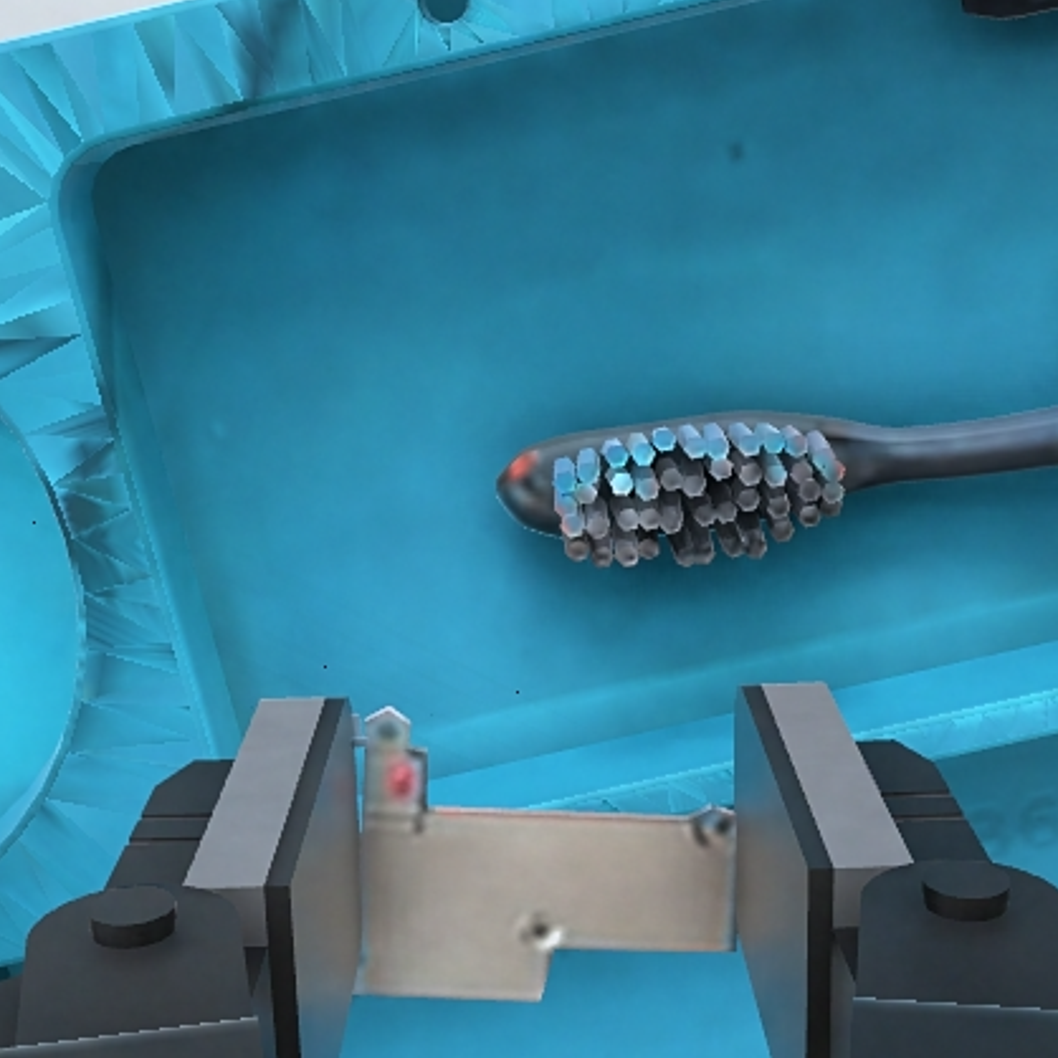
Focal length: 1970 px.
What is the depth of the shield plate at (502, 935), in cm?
15.7
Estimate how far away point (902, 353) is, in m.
0.20
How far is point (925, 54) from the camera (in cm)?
19.3
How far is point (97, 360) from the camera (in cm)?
18.6
